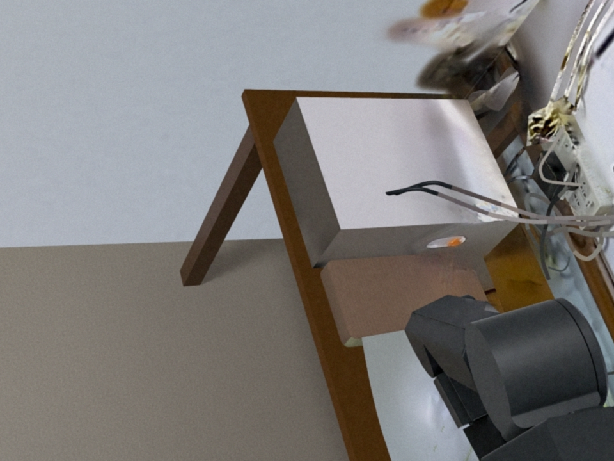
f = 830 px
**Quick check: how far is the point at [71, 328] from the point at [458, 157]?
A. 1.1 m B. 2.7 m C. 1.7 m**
A

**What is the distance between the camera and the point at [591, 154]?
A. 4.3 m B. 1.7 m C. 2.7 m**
B

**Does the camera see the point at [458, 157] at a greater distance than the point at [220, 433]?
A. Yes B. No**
B

